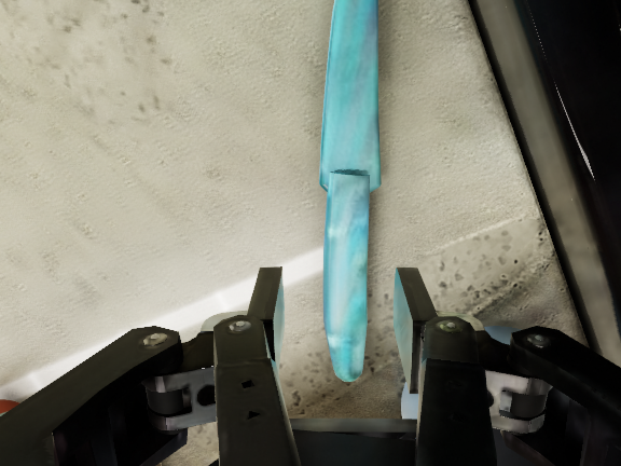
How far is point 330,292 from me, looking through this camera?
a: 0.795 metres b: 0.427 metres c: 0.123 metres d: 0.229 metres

d

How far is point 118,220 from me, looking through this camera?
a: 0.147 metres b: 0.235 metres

b

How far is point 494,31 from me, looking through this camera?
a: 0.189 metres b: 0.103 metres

a

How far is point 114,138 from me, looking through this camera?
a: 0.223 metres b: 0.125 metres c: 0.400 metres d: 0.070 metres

a

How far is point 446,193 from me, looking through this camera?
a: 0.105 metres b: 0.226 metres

b

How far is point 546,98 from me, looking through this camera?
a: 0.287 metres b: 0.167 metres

b

